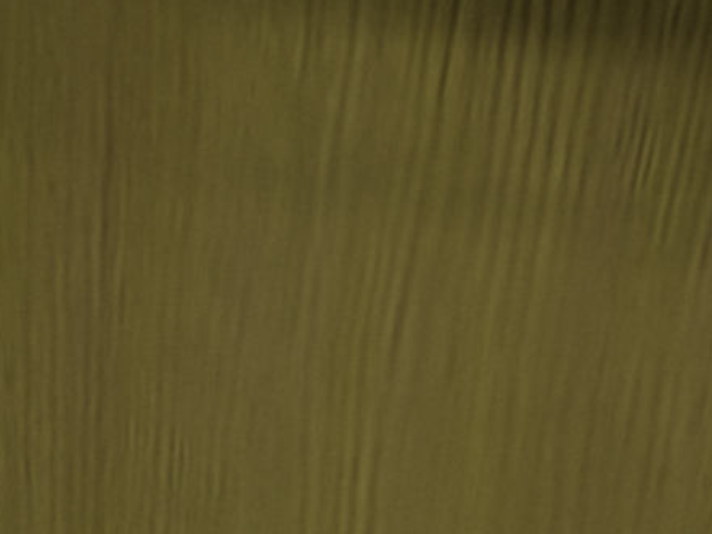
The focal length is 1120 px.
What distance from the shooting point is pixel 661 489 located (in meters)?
0.292

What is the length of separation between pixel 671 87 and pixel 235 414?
14.4 centimetres

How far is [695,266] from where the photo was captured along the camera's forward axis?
0.273m

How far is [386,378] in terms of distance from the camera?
0.299 metres

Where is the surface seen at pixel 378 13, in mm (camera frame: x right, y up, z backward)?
(5, 61, -271)

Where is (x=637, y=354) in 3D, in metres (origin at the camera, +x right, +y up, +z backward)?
(0.071, -0.022, -0.283)

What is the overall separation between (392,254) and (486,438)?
5.6 centimetres

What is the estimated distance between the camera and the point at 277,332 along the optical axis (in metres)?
0.301

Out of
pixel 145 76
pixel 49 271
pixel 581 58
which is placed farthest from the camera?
pixel 49 271

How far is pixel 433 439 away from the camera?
0.987 feet

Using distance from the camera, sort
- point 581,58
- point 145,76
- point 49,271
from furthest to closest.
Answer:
point 49,271 > point 145,76 > point 581,58

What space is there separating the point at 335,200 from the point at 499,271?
0.149 feet

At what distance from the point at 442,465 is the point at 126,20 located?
0.467 ft

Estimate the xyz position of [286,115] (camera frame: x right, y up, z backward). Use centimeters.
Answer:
(-1.7, 3.8, -28.3)

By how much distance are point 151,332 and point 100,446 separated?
0.131ft

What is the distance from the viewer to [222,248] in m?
0.297

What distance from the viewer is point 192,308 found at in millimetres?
304

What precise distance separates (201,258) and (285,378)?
39mm

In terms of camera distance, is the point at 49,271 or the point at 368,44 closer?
the point at 368,44

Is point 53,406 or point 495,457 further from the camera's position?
point 53,406

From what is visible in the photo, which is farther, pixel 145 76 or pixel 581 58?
pixel 145 76

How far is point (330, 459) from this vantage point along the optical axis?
12.16 inches

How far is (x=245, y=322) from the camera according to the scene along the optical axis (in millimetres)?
302
